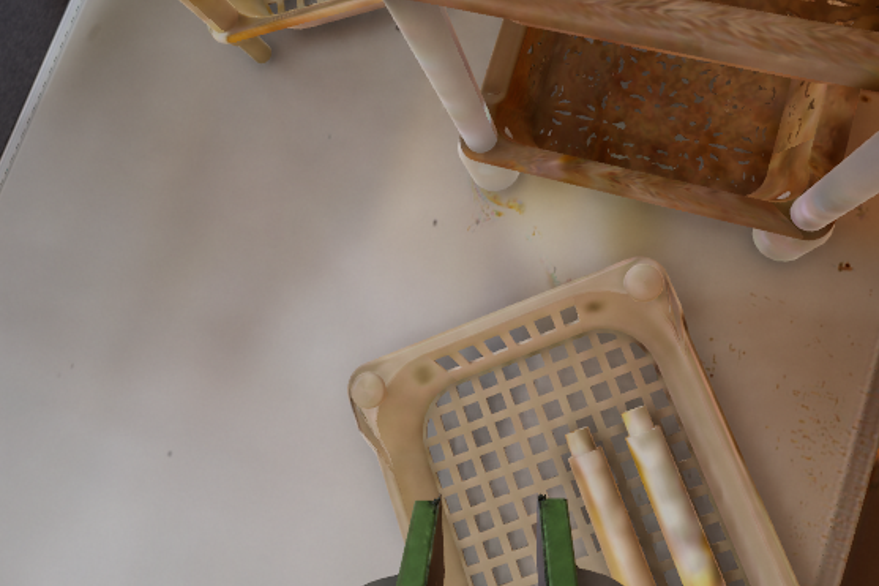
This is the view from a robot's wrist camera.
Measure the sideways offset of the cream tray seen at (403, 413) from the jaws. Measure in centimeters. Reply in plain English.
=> I need to move sideways to line up with the cream tray seen at (403, 413), and the move is 5.0cm left.
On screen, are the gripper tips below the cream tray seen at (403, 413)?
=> Yep.
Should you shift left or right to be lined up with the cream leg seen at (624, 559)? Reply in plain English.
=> The lateral correction needed for the cream leg seen at (624, 559) is to the right.
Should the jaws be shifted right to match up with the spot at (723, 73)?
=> Yep.
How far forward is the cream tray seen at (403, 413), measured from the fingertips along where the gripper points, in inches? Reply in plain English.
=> The gripper's remaining advance to be level with the cream tray seen at (403, 413) is 6.2in.
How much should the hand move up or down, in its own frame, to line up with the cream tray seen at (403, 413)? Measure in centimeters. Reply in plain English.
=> In the gripper frame, the vertical correction needed to align with the cream tray seen at (403, 413) is 4.3cm down.
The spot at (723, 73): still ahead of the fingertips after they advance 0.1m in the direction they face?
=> Yep.
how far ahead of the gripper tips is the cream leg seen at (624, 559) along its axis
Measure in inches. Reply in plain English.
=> In the pointing direction, the distance still to close between the jaws and the cream leg seen at (624, 559) is 4.3in.
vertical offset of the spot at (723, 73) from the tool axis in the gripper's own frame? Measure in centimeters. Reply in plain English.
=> In the gripper frame, the vertical correction needed to align with the spot at (723, 73) is 14.0cm up.
